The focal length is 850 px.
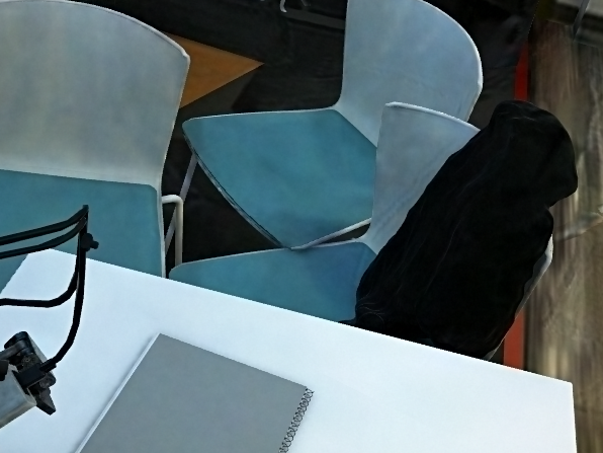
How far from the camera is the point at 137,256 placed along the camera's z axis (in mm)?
1573

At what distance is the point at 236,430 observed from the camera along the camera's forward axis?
3.222 ft

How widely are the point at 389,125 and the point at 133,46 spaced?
505mm

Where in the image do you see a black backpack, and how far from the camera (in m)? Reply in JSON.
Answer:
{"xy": [521, 167], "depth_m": 1.290}

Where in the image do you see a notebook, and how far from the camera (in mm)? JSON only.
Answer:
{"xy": [193, 426], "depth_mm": 977}

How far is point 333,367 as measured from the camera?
1.093m

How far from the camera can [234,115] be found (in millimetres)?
1985

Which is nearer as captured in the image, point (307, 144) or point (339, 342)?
point (339, 342)

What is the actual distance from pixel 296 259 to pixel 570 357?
95.8 centimetres

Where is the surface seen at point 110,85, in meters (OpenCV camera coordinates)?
(-0.370, -0.273, 1.673)

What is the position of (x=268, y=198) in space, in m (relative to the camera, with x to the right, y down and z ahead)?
(-0.068, -0.059, 1.769)

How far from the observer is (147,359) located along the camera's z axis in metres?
1.043

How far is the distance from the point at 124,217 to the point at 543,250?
0.814 metres

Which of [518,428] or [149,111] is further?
[149,111]

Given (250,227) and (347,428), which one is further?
(250,227)

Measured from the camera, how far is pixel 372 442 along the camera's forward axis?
101.0cm

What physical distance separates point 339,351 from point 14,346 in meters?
0.489

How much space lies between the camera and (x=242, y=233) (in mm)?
2393

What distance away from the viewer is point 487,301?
4.189 feet

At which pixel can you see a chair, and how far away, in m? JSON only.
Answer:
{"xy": [298, 204], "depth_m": 1.775}
